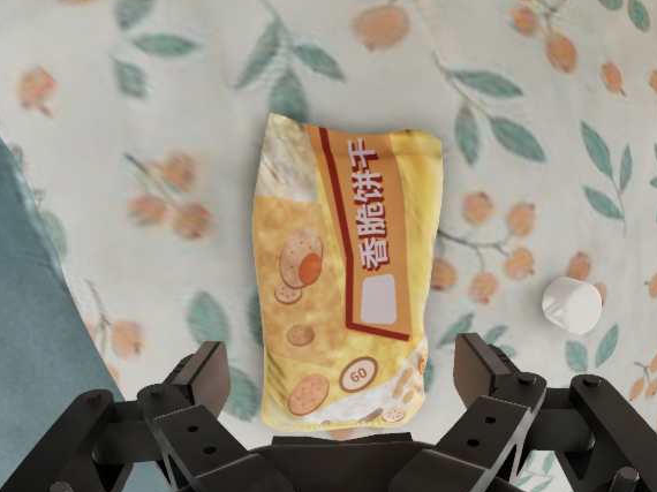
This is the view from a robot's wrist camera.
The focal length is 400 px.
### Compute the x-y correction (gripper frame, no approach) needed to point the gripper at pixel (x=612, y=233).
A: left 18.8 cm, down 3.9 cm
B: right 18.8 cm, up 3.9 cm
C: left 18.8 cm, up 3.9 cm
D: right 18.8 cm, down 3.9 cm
B

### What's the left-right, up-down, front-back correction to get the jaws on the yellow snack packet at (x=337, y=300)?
left 0.2 cm, up 1.0 cm, forward 4.2 cm

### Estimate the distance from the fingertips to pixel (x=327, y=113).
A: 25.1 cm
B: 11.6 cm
B

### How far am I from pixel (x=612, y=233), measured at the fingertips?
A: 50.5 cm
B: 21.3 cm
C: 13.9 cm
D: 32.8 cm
B

